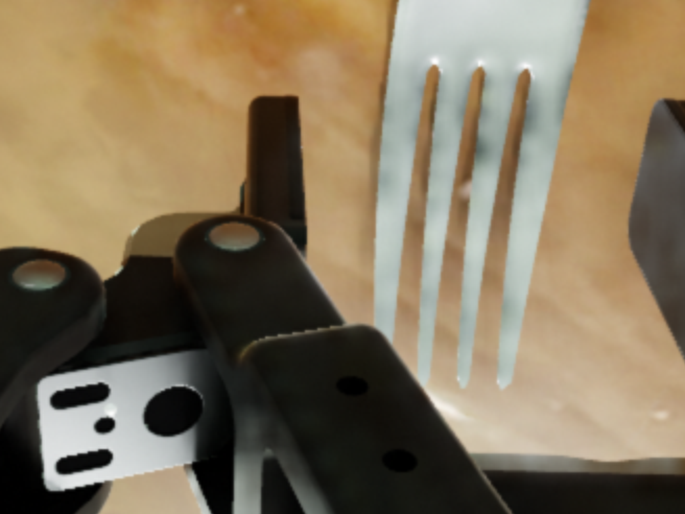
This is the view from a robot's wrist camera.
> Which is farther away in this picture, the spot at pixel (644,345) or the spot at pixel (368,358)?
spot at pixel (644,345)
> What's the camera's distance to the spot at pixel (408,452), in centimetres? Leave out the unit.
9.0
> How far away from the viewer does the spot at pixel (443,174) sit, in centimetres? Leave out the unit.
18.5
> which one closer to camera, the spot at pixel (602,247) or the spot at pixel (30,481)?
spot at pixel (30,481)
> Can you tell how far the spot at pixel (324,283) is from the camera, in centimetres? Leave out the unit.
19.6
